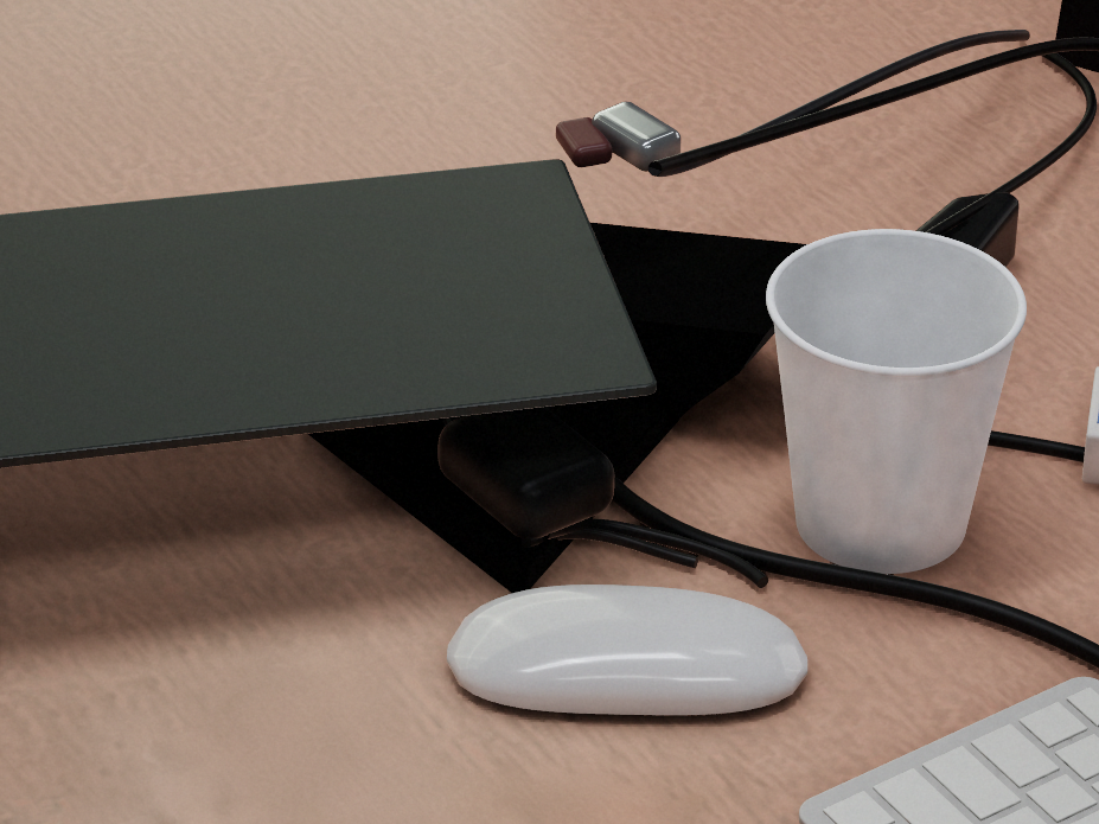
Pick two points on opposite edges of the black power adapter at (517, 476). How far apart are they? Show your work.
Actual size ≈ 4.0 cm
Edges: (488, 512), (563, 422)
Apparent size = sqrt((563 - 488)^2 + (512 - 422)^2) = 117 px
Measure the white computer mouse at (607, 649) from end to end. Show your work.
Actual size ≈ 11.1 cm
Edges: (448, 645), (806, 654)
Apparent size = sqrt((806 - 448)^2 + (654 - 645)^2) = 358 px
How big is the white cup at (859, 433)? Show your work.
Actual size ≈ 10.9 cm
Edges: (824, 558), (916, 231)
Apparent size = sqrt((916 - 824)^2 + (558 - 231)^2) = 340 px
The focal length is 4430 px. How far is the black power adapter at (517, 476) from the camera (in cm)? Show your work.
Depth = focal length * actual size / apparent size = 4430 * 4.0 / 117 = 151.5 cm
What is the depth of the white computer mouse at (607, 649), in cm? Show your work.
Depth = focal length * actual size / apparent size = 4430 * 11.1 / 358 = 137.4 cm
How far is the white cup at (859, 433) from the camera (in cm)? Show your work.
Depth = focal length * actual size / apparent size = 4430 * 10.9 / 340 = 142.0 cm
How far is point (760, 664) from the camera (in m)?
1.362
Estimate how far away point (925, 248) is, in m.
1.428
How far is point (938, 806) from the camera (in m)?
1.321
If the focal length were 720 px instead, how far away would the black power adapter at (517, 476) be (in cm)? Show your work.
Depth = focal length * actual size / apparent size = 720 * 4.0 / 117 = 24.6 cm
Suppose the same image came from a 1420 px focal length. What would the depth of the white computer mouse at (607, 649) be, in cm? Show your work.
Depth = focal length * actual size / apparent size = 1420 * 11.1 / 358 = 44.0 cm
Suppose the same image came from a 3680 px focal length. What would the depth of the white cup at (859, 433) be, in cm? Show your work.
Depth = focal length * actual size / apparent size = 3680 * 10.9 / 340 = 118.0 cm
